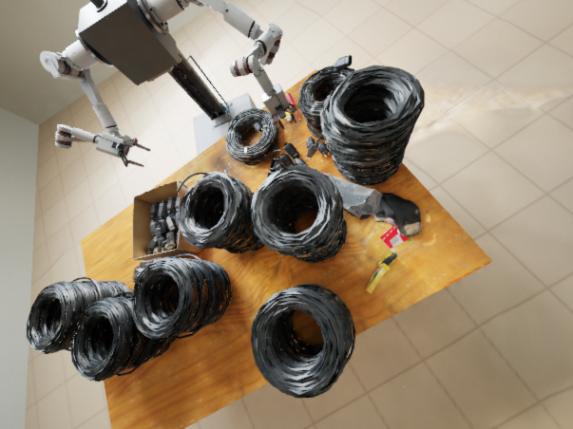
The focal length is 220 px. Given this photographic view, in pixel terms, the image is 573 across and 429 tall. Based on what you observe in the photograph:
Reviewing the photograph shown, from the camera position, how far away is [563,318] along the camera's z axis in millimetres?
1241

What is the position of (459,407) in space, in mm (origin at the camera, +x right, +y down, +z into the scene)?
(1018, 1139, 1268)

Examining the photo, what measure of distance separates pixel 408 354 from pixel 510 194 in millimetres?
1266

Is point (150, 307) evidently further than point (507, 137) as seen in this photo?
No

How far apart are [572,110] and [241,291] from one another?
7.979 feet

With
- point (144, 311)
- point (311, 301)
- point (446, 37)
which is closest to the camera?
point (311, 301)

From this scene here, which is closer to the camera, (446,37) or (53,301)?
(53,301)

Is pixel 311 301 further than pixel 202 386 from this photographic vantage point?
No

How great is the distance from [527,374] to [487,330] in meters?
0.261

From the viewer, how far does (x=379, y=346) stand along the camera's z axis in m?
1.451

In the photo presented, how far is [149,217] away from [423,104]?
1.299 metres

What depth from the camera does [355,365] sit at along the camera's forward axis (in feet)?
4.796

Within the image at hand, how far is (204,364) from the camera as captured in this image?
3.176 feet

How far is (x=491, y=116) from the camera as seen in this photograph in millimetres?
1610

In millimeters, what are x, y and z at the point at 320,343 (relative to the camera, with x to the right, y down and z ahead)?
(137, 514, 859)

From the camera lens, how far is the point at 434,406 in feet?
4.262

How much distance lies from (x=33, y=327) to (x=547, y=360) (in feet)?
8.537

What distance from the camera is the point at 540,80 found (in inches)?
62.15

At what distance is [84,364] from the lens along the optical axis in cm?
80.2

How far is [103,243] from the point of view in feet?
4.373

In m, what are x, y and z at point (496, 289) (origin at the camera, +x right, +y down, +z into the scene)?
(1.313, 0.468, 1.356)

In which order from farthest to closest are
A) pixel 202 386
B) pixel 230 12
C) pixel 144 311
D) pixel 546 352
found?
pixel 546 352 > pixel 202 386 > pixel 230 12 > pixel 144 311

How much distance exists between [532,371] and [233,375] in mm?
1657
